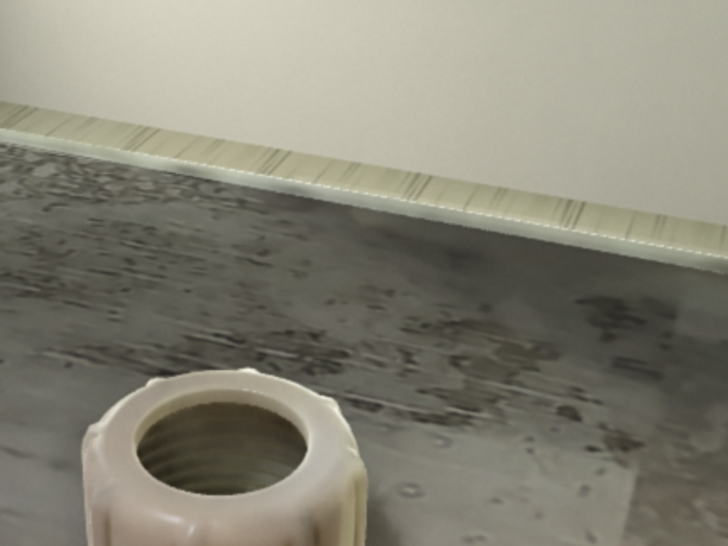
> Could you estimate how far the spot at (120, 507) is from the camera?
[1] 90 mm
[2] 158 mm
[2]
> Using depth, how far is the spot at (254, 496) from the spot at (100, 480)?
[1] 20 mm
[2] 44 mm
[1]
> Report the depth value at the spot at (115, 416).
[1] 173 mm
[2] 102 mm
[1]
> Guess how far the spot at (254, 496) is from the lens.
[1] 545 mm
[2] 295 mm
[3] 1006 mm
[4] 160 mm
[4]
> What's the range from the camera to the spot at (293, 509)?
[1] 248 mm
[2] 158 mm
[2]
